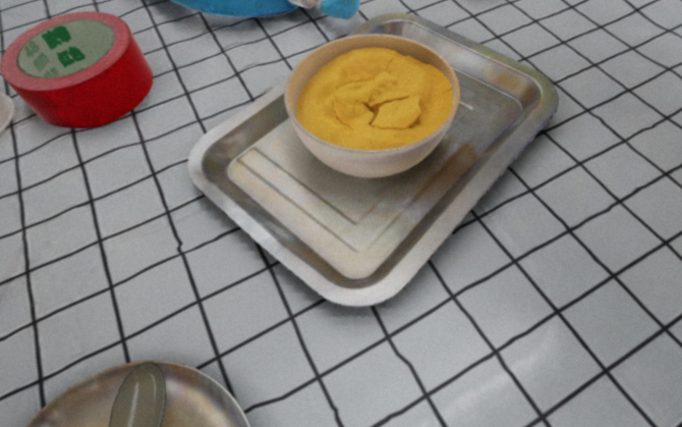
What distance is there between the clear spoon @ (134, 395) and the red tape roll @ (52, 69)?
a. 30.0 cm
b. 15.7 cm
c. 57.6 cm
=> a.
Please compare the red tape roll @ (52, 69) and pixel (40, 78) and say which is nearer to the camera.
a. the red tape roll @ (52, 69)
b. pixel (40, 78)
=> b.
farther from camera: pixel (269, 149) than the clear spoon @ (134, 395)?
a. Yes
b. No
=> a.
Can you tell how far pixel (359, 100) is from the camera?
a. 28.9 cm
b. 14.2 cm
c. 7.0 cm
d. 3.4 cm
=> a.
